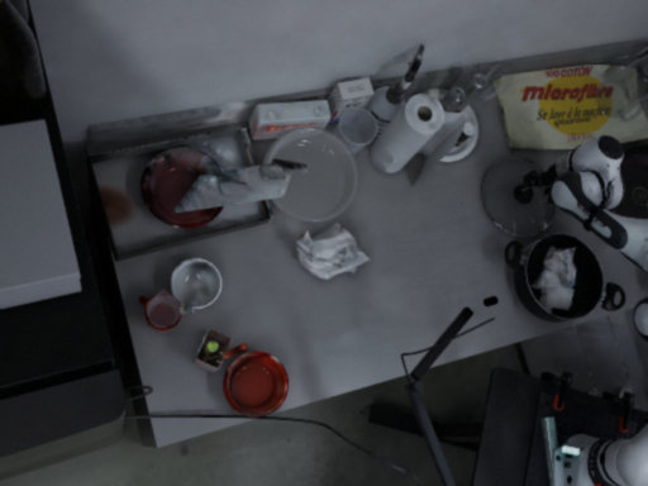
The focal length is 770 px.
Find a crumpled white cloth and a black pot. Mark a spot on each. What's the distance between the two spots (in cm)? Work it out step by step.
Crumpled white cloth: at (554, 280), depth: about 219.1 cm
Black pot: at (586, 286), depth: about 223.2 cm
Gap in the image plane: about 10.7 cm
Depth gap = 223.2 - 219.1 = 4.1 cm
Straight-line distance = sqrt(gap in the image plane^2 + depth gap^2) = sqrt(10.7^2 + 4.1^2) = 11.5 cm
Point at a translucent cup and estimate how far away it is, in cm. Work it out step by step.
Location: (357, 127)
Opposite edges: (342, 113), (370, 142)
Apparent size = sqrt((370 - 342)^2 + (142 - 113)^2) = 40 px
Actual size: about 11.2 cm
Depth = focal length * actual size / apparent size = 770 * 11.2 / 40 = 215.6 cm
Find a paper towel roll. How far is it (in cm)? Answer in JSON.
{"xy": [410, 125], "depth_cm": 192.6}
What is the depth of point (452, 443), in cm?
293.0
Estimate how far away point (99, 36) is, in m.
1.497
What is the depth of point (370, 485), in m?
2.888
